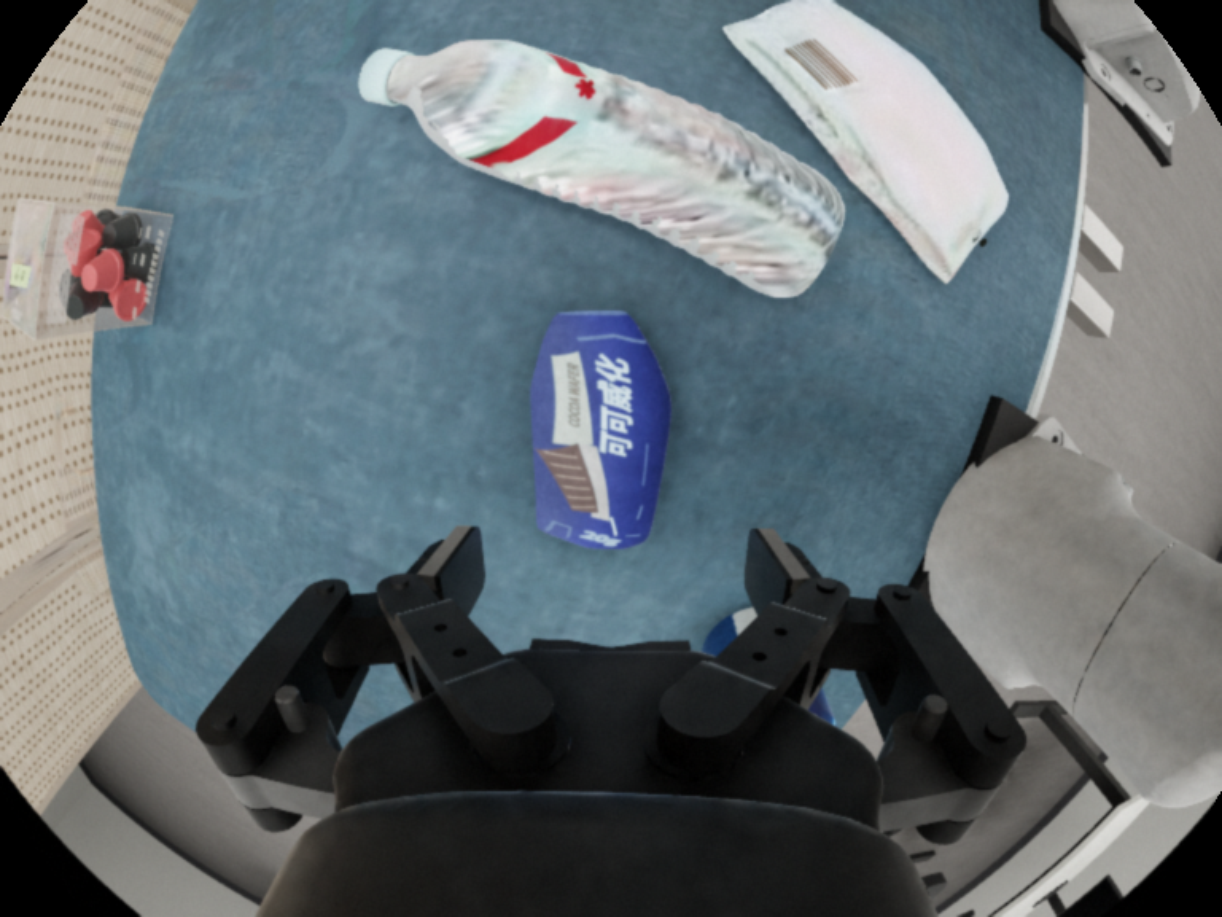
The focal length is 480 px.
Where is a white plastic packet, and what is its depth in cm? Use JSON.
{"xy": [825, 50], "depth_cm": 17.2}
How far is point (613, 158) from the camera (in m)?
0.159
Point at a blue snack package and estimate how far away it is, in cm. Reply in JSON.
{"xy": [573, 424], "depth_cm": 22.9}
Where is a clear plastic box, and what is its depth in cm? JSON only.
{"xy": [120, 279], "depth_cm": 18.1}
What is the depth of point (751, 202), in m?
0.159
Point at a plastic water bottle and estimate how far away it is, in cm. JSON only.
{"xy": [686, 183], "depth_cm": 16.0}
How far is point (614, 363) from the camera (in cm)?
22.3
